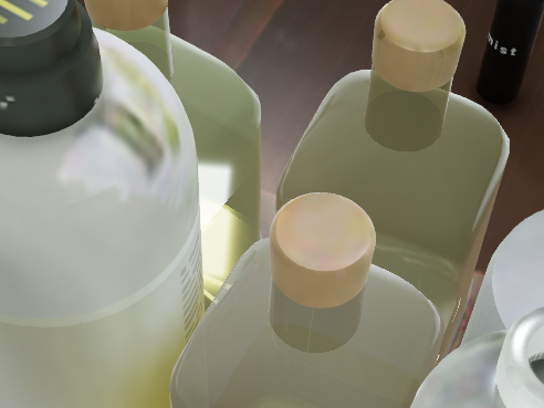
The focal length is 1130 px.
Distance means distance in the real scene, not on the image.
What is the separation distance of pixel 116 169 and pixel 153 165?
1.2cm

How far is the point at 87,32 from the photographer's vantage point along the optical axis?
28.3 cm

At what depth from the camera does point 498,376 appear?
28.6cm

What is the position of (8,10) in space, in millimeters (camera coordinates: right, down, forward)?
(-63, -46, 271)

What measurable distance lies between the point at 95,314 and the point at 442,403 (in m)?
0.099

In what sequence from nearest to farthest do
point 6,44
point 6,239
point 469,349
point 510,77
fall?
point 6,44 → point 6,239 → point 469,349 → point 510,77

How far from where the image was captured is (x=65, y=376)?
0.343 m

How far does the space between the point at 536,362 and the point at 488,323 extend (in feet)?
0.223

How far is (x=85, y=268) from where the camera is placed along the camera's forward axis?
300 mm

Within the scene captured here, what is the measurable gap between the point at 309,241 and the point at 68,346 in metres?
0.080

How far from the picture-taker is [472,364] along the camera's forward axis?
12.16 inches

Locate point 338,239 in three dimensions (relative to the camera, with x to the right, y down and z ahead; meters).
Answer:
(0.018, 0.010, 0.303)

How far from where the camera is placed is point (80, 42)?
0.920 feet

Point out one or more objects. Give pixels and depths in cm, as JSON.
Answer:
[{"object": "black bottle", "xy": [504, 69], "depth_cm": 56.3}]

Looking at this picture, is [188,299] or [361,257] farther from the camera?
[188,299]

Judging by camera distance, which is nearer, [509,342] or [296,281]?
[509,342]

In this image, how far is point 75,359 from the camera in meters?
0.336

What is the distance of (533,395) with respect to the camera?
27.2cm
